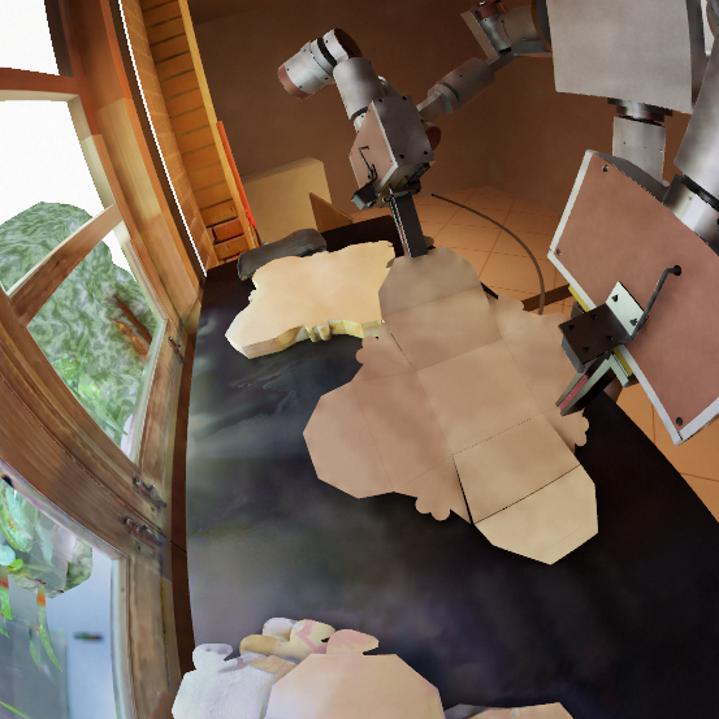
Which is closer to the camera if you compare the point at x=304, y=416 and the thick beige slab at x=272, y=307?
Closer: the point at x=304, y=416
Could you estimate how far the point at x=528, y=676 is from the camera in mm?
Depth: 193 millimeters.
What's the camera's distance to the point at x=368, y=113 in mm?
Roughly 323 millimeters from the viewpoint.
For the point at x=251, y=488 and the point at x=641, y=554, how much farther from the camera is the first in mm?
By about 151 millimeters.
